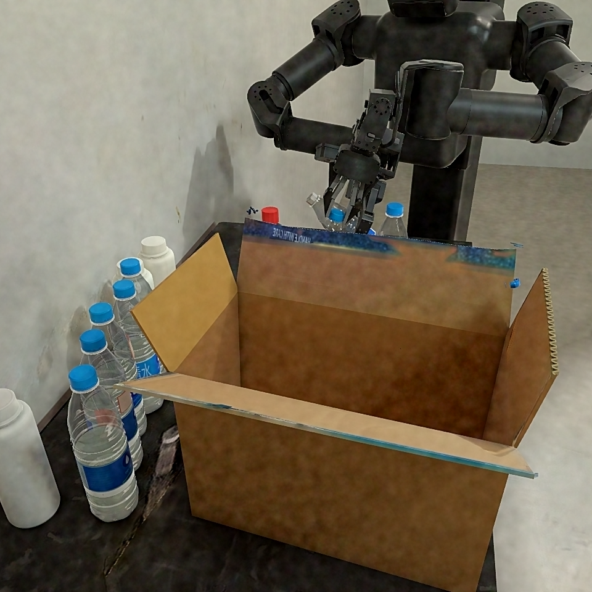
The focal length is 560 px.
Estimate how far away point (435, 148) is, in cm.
140.6
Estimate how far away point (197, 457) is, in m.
0.663
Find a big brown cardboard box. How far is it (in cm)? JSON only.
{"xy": [320, 430], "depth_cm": 44.5}
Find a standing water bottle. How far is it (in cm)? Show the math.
Location: (105, 430)
Edge pixels: (72, 449), (125, 435)
Apparent size = sqrt((125 - 72)^2 + (449 - 435)^2) = 55 px
Real size: about 6.2 cm
Distance from the camera = focal length * real size / apparent size = 560 * 6.2 / 55 = 63.1 cm
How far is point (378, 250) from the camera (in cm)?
69.3
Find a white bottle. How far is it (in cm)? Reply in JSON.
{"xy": [20, 452], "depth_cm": 66.0}
